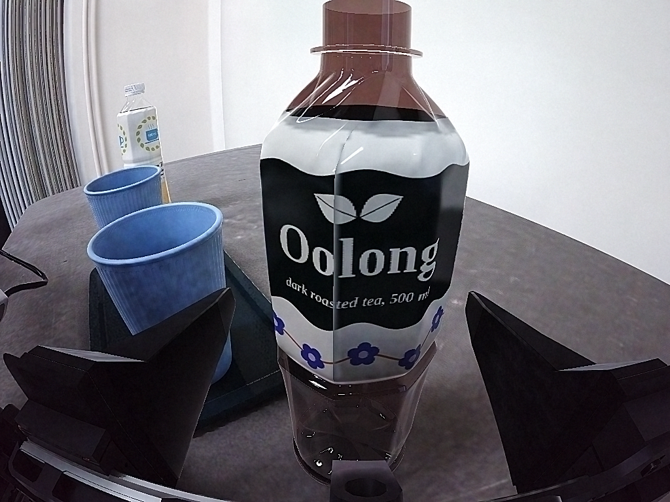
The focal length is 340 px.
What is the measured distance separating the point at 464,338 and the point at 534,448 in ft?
0.618

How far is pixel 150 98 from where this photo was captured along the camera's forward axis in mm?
1145

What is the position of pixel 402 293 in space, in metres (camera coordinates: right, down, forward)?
(0.017, 0.011, 0.085)

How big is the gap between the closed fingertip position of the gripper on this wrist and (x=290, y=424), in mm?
112

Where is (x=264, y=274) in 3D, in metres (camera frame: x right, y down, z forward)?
(-0.072, 0.024, 0.339)

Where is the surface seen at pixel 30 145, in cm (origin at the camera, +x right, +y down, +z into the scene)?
(-130.2, -45.2, 97.0)

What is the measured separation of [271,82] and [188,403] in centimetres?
107.1

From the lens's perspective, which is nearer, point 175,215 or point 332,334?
point 332,334

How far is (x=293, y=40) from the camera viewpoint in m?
0.819

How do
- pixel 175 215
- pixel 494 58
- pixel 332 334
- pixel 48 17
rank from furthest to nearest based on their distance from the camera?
pixel 48 17 > pixel 494 58 > pixel 175 215 > pixel 332 334

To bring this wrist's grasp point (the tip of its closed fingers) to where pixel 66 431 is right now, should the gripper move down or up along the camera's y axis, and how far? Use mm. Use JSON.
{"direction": "down", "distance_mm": 21}

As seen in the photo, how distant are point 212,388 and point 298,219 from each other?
173 mm

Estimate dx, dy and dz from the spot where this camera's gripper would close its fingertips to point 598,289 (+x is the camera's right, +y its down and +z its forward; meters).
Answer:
(0.295, 0.025, 0.175)

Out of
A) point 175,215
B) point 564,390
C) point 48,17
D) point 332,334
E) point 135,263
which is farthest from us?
point 48,17

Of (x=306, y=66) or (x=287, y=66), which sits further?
(x=287, y=66)

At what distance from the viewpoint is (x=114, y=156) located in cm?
114.5

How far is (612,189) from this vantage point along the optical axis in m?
0.348

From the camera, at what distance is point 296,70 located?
0.853 metres

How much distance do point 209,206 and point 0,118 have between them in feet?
5.153

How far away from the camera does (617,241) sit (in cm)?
35.9

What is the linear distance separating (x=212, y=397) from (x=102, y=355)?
0.148m

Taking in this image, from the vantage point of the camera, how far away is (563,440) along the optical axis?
6.2cm

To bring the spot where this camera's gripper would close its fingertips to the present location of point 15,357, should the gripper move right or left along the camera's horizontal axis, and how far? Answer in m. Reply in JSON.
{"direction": "left", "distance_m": 0.076}

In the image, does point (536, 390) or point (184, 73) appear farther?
point (184, 73)

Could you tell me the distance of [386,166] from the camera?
0.227 feet

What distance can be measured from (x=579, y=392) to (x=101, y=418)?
0.107 m

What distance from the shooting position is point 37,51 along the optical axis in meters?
0.826
